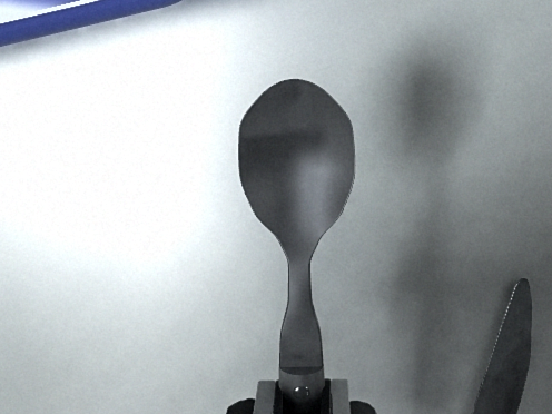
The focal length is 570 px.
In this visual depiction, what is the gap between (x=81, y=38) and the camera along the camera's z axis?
7.94 inches

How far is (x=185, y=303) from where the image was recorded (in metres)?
0.227

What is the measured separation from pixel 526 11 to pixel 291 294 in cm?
13.0

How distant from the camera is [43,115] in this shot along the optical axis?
0.211 m

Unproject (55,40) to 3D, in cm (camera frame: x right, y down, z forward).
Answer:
(-7.7, -5.8, 20.3)

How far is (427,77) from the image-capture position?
0.195 meters

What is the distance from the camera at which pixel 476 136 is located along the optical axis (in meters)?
0.199

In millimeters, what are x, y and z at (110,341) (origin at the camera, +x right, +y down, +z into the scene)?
(-66, 54, 235)

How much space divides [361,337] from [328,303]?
20 mm

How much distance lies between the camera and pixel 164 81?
0.667 ft

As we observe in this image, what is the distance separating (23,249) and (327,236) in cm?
11.7

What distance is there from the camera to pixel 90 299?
0.755 feet

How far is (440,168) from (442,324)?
6.3cm

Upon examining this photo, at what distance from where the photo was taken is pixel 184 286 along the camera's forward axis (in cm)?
22.5

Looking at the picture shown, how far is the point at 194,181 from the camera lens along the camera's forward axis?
0.699 ft

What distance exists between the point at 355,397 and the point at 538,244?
96 mm

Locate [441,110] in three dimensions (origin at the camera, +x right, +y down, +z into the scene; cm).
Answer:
(5.9, -3.5, 19.8)

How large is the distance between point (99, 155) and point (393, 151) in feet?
0.354
